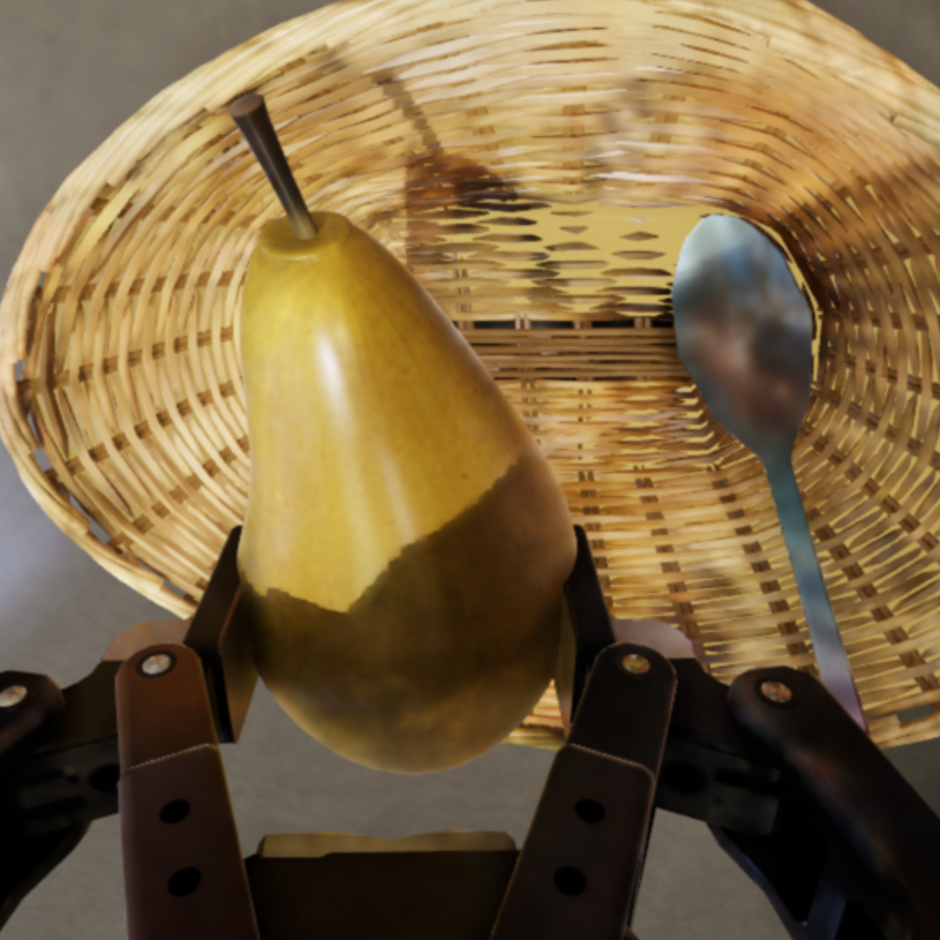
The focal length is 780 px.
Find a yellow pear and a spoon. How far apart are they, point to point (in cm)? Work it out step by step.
Yellow pear: pixel (386, 420), depth ≈ 10.9 cm
Spoon: pixel (728, 315), depth ≈ 18.1 cm
Offset across the image ≈ 7.9 cm
Depth offset = 18.1 - 10.9 = 7.2 cm
Total distance = sqrt(offset across the image^2 + depth offset^2) = sqrt(7.9^2 + 7.2^2) = 10.7 cm
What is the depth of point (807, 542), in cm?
17.2
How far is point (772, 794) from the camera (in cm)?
10.7
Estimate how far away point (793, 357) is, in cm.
17.2
